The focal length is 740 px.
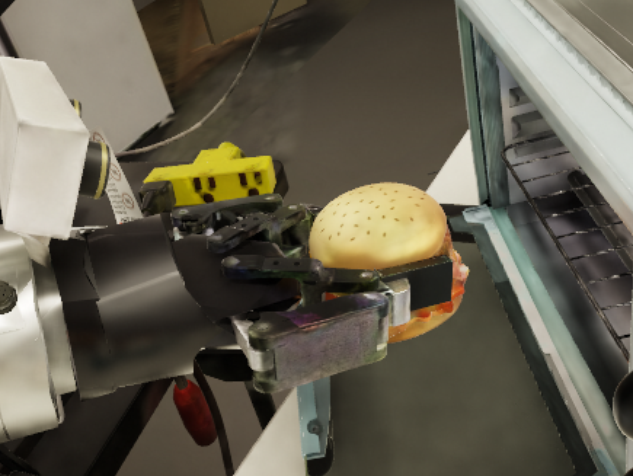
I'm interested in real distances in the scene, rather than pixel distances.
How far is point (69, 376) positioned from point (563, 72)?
0.792 ft

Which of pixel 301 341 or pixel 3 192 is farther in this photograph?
pixel 301 341

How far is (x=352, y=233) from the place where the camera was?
33.7 centimetres

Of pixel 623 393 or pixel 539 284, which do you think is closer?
pixel 623 393

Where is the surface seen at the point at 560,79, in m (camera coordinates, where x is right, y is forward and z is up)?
(0.102, 0.317, 0.066)

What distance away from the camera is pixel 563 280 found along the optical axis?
0.465 metres

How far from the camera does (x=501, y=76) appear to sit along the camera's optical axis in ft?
1.547

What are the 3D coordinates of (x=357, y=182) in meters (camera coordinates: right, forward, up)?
(0.118, 2.183, 0.161)

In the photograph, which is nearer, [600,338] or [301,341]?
[301,341]

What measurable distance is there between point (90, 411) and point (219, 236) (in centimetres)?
20.4

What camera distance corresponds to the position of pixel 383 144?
2.334 meters

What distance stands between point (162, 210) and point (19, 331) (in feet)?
1.121

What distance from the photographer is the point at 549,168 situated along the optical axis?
1.680 feet

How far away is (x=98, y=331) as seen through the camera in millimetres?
285

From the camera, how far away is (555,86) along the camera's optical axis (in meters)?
0.313

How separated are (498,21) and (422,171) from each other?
1787 millimetres

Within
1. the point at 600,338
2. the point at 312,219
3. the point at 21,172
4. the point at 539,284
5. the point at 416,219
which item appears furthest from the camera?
the point at 539,284

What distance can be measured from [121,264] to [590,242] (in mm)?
321

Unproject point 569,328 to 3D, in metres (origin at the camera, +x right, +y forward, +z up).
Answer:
(0.146, 0.432, -0.052)

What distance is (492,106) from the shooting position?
1.580 feet

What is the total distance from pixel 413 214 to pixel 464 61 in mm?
172

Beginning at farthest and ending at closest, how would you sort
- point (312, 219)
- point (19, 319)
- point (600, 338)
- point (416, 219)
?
1. point (600, 338)
2. point (312, 219)
3. point (416, 219)
4. point (19, 319)

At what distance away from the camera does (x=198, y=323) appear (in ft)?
0.976
